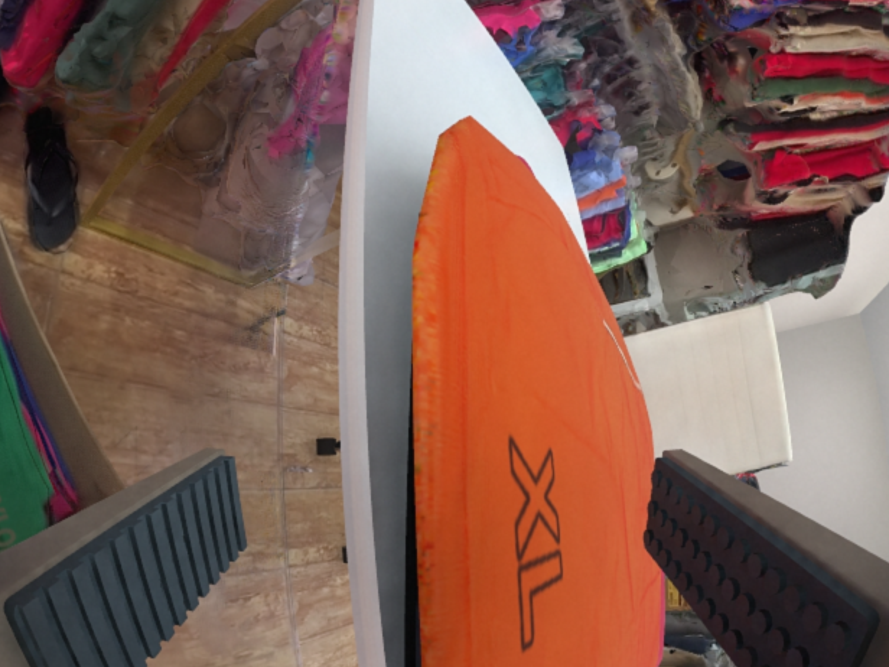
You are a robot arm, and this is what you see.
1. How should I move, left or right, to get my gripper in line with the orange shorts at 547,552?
right
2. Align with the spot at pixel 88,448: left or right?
left
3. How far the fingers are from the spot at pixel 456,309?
4.6 cm
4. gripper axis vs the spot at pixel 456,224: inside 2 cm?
no
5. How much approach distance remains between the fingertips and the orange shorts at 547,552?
4.1 cm
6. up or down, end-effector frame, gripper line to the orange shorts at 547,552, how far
4.1 cm down
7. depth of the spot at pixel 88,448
34.7 cm
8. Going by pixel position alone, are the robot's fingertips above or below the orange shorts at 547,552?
above
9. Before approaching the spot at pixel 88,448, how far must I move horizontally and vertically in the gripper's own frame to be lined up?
35.6 cm left and 8.8 cm down
